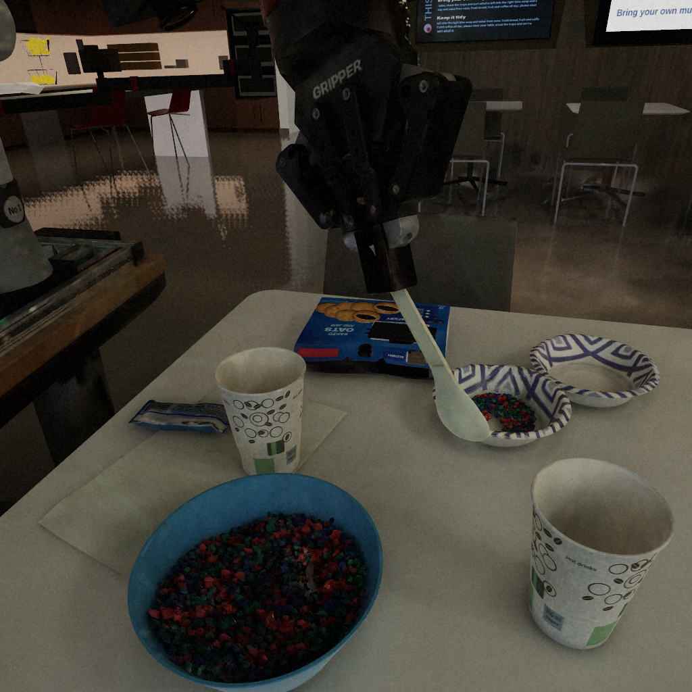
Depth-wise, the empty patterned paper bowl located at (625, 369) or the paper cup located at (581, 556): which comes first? The nearer one is the paper cup.
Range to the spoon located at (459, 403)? Its depth is about 12.8 inches.
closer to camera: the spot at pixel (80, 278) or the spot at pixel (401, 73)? It's the spot at pixel (401, 73).
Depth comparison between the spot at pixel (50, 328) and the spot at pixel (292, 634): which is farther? The spot at pixel (50, 328).
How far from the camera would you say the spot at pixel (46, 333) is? 30.4 inches or so.
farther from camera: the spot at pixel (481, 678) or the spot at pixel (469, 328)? That would be the spot at pixel (469, 328).
